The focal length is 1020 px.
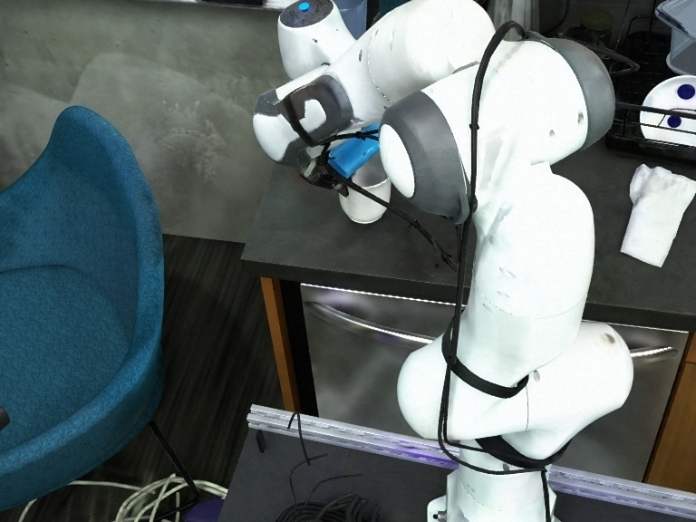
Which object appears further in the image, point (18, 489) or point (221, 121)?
point (221, 121)

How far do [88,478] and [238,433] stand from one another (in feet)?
1.17

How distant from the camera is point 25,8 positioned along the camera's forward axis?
2.32 metres

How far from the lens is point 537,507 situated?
1.25m

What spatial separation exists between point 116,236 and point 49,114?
726 mm

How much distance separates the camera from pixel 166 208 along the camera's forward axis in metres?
2.75

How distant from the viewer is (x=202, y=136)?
251.6 centimetres

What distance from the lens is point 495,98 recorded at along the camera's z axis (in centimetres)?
86.4

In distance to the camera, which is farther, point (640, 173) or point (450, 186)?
point (640, 173)

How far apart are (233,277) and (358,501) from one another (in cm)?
144.2

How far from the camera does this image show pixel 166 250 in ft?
9.18

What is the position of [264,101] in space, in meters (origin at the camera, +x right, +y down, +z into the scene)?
(-0.100, -0.191, 1.222)

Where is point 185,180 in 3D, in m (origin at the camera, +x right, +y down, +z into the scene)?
(-0.421, -0.208, 2.651)

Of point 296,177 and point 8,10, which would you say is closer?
point 296,177

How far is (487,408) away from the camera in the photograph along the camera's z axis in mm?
1045

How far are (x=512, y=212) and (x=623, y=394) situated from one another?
0.32 metres

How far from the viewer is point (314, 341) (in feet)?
5.65

